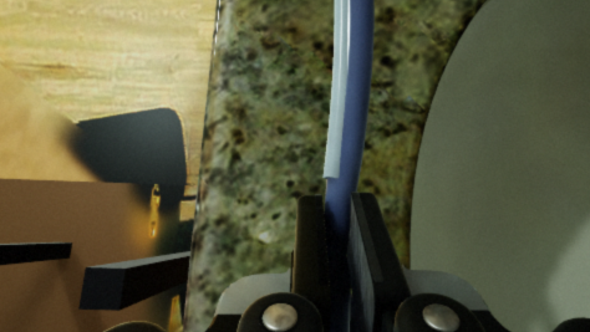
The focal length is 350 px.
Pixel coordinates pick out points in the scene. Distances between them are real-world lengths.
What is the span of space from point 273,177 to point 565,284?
300mm

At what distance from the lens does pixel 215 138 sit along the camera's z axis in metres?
0.17

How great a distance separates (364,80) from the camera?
94 mm

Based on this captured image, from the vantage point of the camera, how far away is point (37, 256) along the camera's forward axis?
84.6 centimetres

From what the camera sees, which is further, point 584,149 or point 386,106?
point 584,149

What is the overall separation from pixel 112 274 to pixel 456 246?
33.0 cm

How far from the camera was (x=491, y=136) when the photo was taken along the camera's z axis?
11.96 inches

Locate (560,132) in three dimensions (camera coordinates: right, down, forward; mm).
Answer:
(248, -31, 318)

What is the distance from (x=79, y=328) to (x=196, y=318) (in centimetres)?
99.1

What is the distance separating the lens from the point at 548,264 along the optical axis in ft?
1.00

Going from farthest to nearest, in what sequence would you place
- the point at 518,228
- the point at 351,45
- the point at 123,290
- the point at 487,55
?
1. the point at 123,290
2. the point at 518,228
3. the point at 487,55
4. the point at 351,45

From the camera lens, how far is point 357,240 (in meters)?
0.08

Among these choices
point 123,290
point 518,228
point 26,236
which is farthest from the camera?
point 26,236

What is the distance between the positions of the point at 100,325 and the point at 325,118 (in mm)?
1012

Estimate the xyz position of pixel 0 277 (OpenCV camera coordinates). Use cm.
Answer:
(-76.2, 28.9, 95.5)

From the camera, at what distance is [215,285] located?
15.5cm

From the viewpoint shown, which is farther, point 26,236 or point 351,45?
point 26,236

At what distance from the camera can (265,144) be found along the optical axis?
0.17 m

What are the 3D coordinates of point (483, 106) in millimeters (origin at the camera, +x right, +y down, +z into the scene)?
(163, -52, 296)

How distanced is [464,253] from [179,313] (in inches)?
33.12

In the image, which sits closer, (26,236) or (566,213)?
(566,213)

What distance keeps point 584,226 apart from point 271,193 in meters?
0.32

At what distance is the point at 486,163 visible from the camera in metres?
0.30
